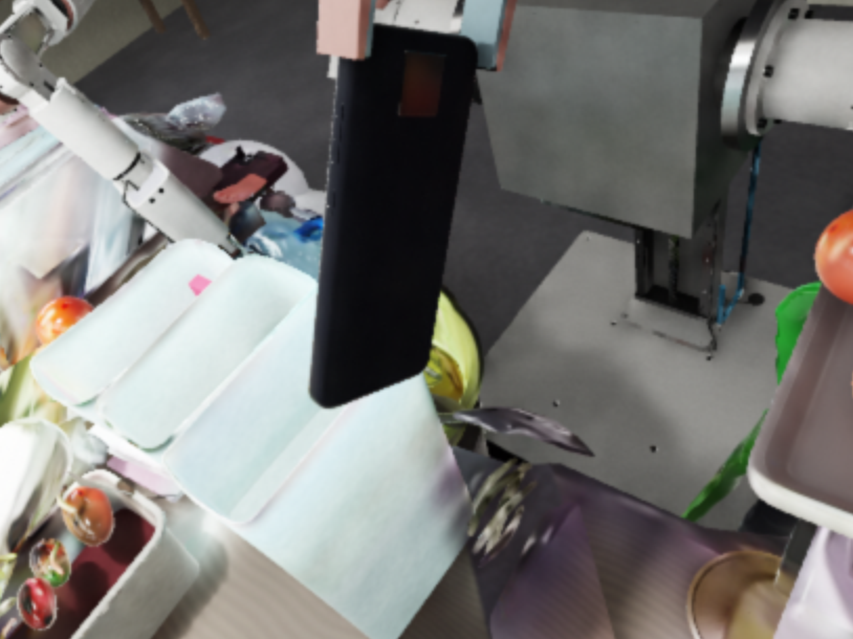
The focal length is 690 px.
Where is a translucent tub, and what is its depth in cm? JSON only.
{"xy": [166, 403], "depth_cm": 49.2}
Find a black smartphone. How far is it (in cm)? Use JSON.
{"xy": [380, 344], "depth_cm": 31.0}
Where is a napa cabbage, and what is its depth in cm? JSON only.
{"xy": [19, 472], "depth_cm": 60.0}
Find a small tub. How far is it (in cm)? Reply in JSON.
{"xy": [112, 629], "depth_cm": 55.6}
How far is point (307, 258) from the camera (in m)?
0.82
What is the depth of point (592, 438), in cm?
121.4
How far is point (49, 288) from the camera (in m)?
0.71
